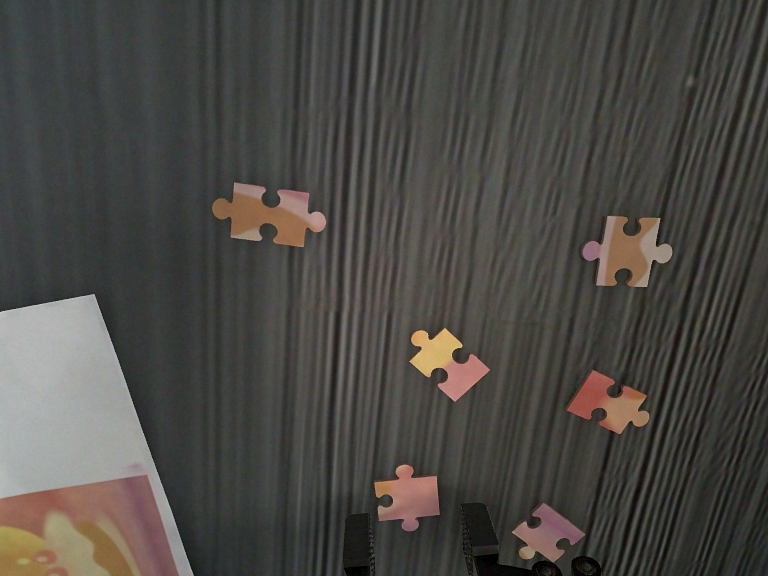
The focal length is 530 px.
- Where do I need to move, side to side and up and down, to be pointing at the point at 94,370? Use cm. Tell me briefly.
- You'd go 9.9 cm to the left and 5.2 cm up.
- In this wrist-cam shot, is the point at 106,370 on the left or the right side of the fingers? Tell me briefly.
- Left, as far as I can tell.
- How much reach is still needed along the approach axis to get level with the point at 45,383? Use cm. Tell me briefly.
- Something like 1.5 cm.
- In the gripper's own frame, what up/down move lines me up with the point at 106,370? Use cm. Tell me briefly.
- Go 5.2 cm up.
